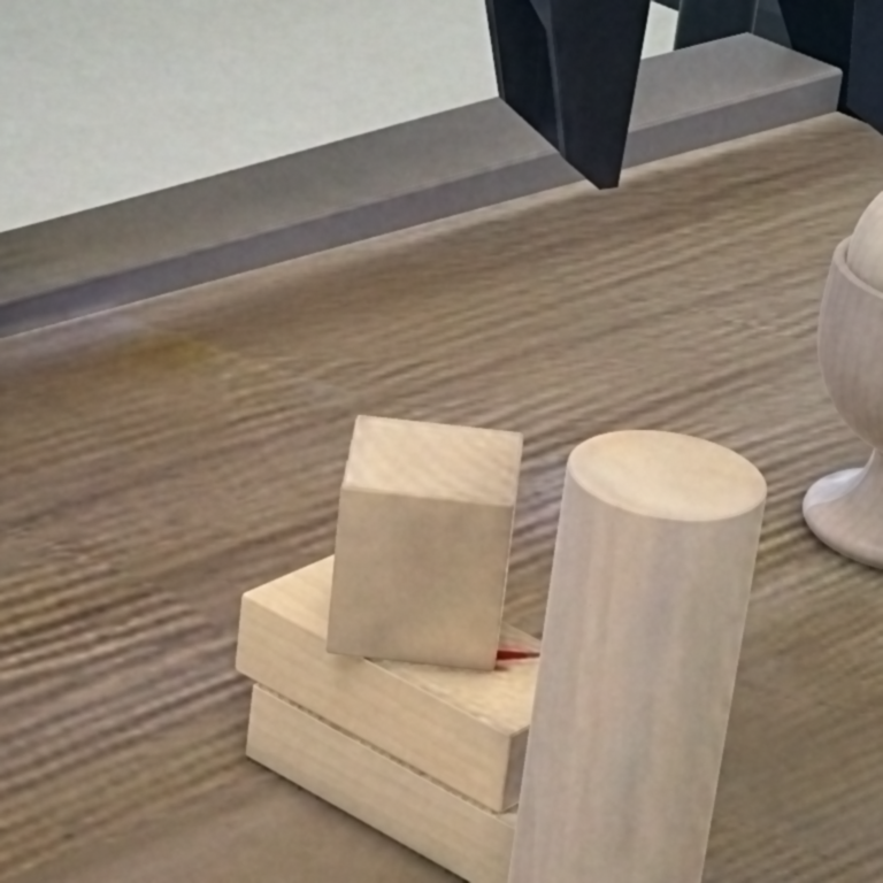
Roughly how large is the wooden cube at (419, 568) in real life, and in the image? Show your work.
Real size ≈ 4.1 cm
Endpoints: (409, 662), (436, 423)
Size in the image = √((436 − 409)² + (662 − 423)²) = 241 px
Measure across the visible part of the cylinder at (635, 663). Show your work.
Real size ≈ 3.0 cm
Endpoints: (540, 650), (735, 678)
Size in the image = √((735 − 540)² + (678 − 650)²) = 197 px
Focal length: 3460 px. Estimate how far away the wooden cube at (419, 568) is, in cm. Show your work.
Depth = focal length × real size / size in the image = 3460 × 4.1 / 241 = 58.9 cm
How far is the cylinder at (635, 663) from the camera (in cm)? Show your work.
Depth = focal length × real size / size in the image = 3460 × 3.0 / 197 = 52.7 cm
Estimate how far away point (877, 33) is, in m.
0.56
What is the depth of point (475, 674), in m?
0.57
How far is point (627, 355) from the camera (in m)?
0.78
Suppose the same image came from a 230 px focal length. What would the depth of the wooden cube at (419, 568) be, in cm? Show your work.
Depth = focal length × real size / size in the image = 230 × 4.1 / 241 = 3.9 cm
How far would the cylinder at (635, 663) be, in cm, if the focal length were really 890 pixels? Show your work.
Depth = focal length × real size / size in the image = 890 × 3.0 / 197 = 13.6 cm
